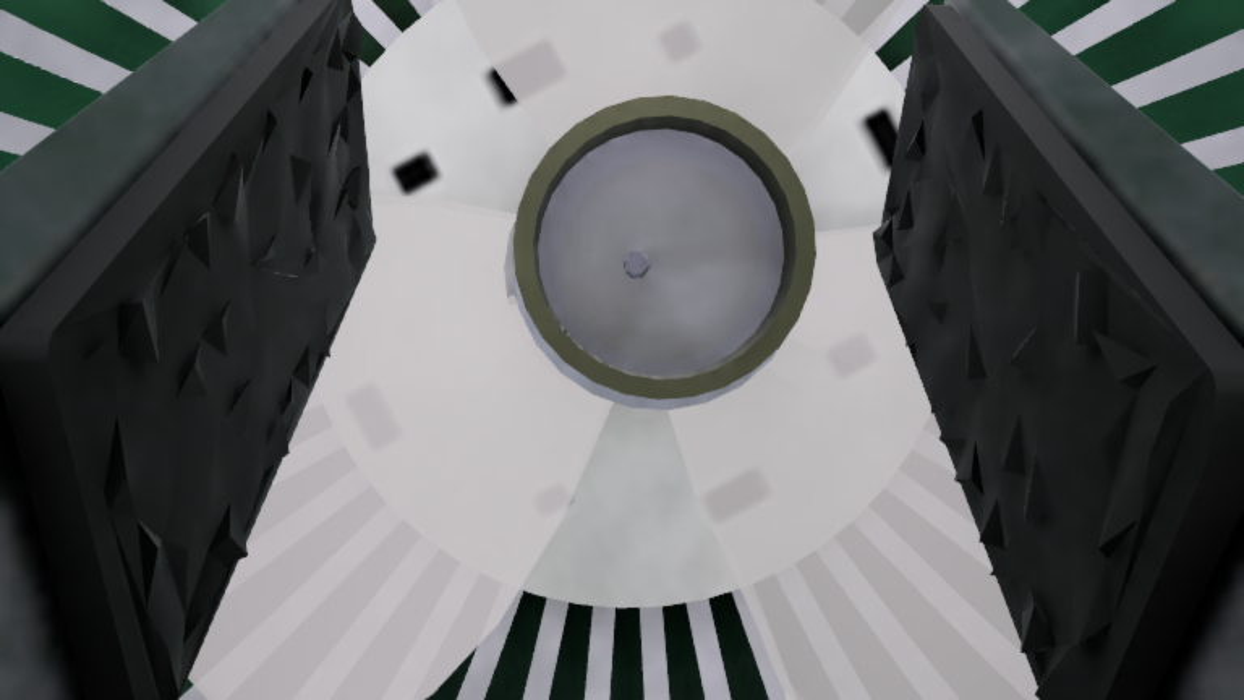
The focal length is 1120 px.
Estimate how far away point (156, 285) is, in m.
0.050
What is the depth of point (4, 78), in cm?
15.4
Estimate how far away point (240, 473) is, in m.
0.062
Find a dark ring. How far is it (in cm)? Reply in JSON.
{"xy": [684, 112], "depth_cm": 10.5}
